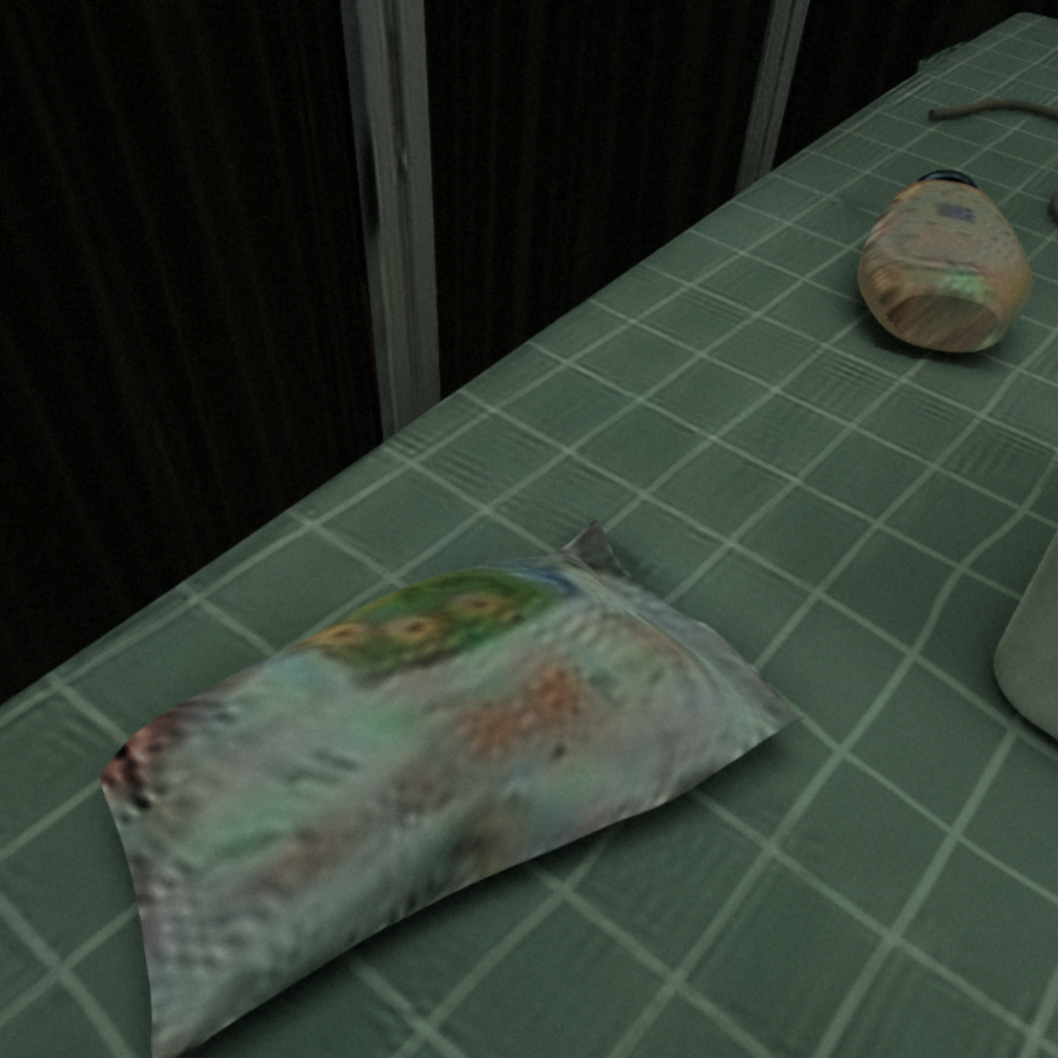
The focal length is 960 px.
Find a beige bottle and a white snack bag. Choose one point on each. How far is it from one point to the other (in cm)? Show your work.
Beige bottle: pixel (967, 256), depth ≈ 44.5 cm
White snack bag: pixel (592, 734), depth ≈ 25.7 cm
Difference in the image plane ≈ 25.6 cm
Depth difference = 44.5 - 25.7 = 18.8 cm
Distance = √(difference in the image plane² + depth difference²) = √(25.6² + 18.8²) = 31.8 cm
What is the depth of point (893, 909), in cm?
26.5
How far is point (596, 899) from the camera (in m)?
0.262
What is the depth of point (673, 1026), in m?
0.240
